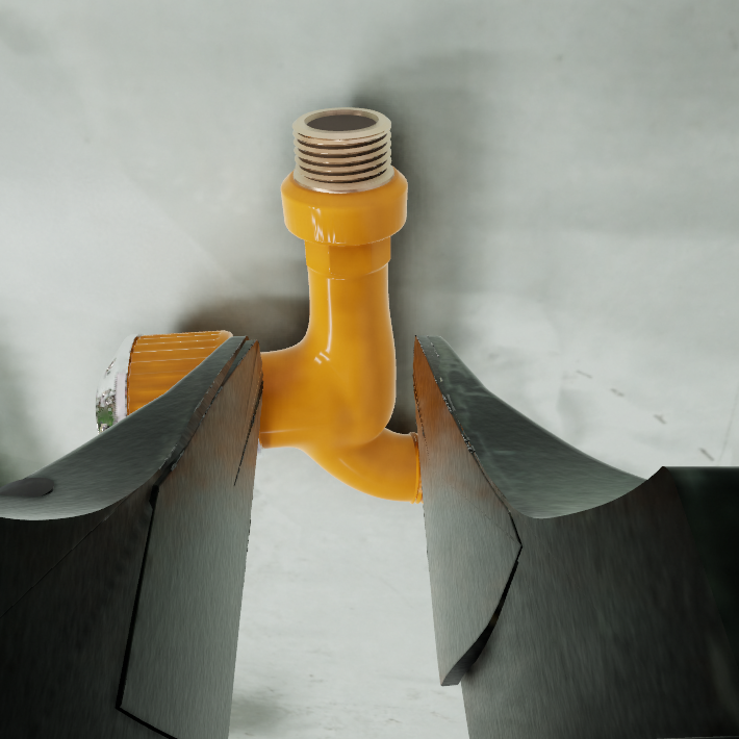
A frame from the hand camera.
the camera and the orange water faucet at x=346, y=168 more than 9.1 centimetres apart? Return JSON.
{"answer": true}
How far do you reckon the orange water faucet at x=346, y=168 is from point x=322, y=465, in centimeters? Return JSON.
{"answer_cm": 8.4}
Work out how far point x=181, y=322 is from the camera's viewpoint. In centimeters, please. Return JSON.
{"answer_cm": 19.3}
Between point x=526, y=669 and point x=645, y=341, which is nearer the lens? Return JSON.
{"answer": "point x=526, y=669"}
